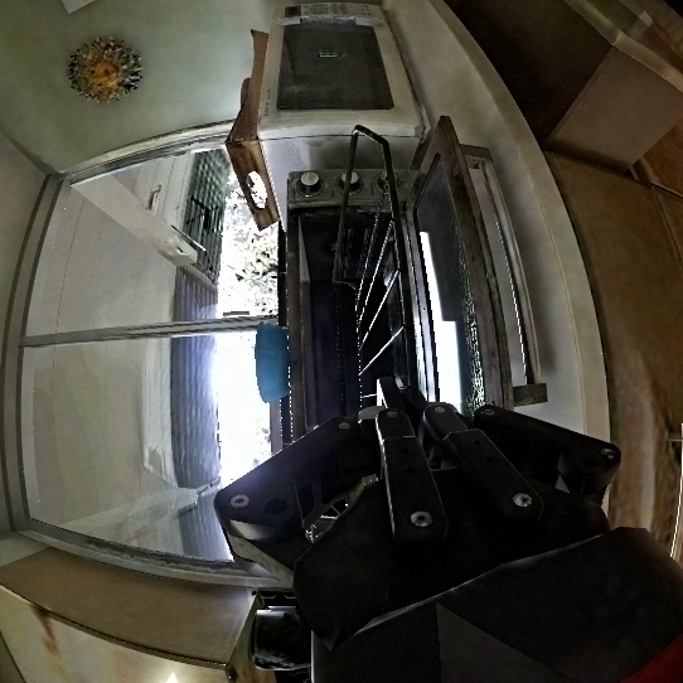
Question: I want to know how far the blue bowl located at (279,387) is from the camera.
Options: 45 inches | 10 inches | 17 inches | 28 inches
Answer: 17 inches

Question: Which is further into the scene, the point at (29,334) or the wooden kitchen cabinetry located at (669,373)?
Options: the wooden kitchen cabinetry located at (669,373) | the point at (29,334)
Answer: the point at (29,334)

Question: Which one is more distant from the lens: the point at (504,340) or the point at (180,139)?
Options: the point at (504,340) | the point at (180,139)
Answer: the point at (180,139)

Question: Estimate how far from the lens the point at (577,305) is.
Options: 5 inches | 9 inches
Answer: 9 inches

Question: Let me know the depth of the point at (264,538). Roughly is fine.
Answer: 3 inches

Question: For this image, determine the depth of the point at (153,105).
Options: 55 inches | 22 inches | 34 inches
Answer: 34 inches

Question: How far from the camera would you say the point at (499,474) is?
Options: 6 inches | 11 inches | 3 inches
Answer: 3 inches

